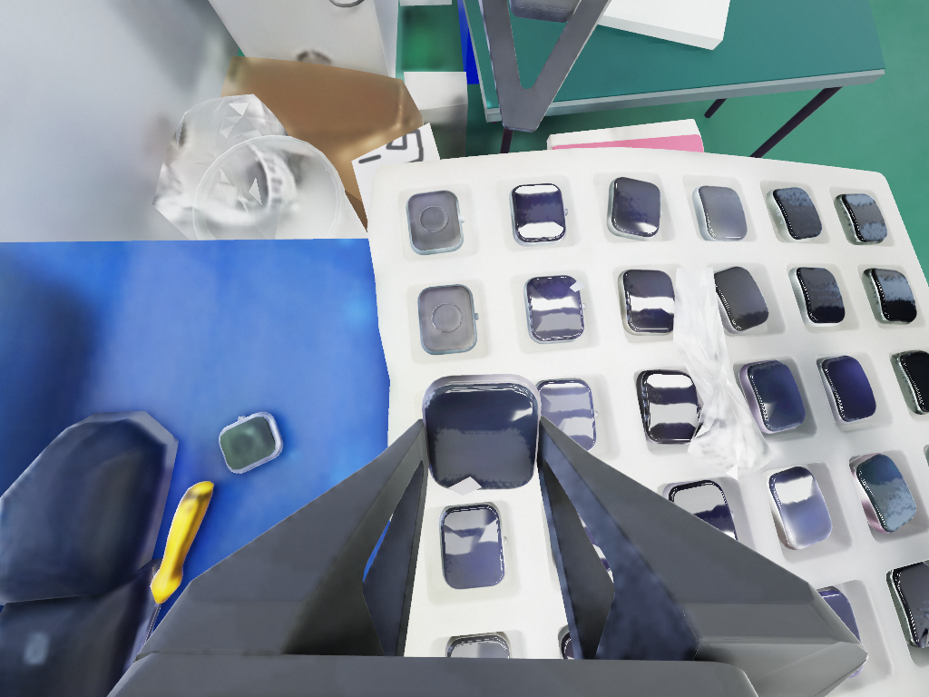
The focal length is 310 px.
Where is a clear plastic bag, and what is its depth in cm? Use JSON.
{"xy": [229, 112], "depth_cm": 48.7}
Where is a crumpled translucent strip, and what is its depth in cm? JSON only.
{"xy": [699, 338], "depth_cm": 21.3}
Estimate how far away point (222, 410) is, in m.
0.255
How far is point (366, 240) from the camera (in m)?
0.274
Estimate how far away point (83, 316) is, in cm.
26.8
